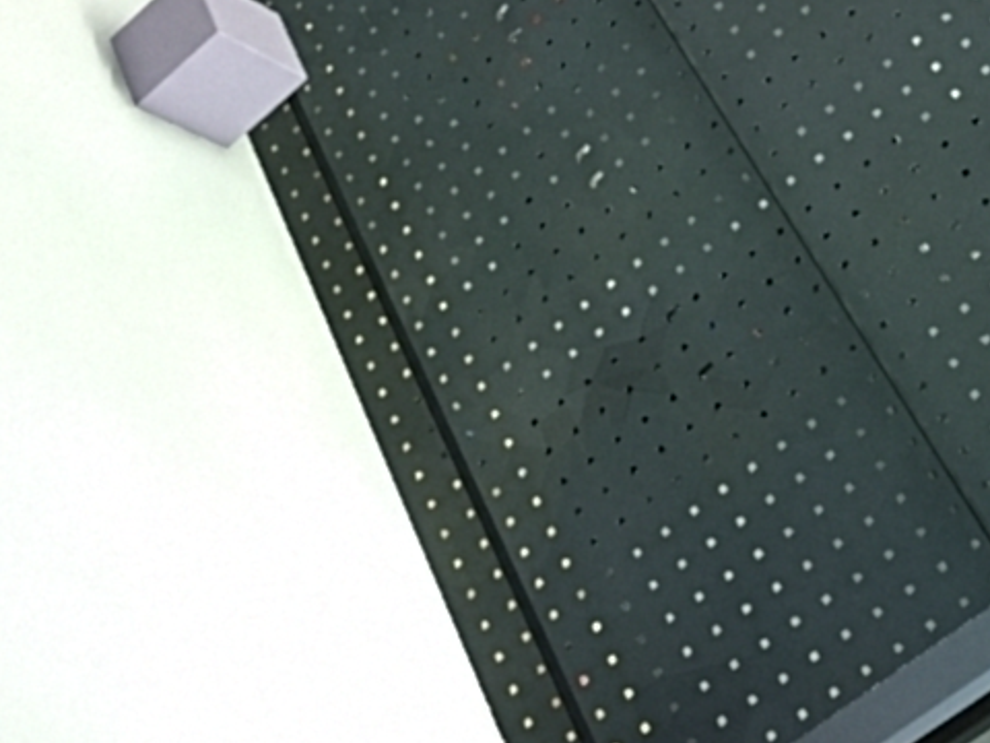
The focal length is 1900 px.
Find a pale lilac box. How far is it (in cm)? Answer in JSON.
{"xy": [201, 65], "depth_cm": 124.6}
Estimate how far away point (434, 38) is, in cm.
151.1
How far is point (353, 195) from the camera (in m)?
1.504
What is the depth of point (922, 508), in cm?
117.6
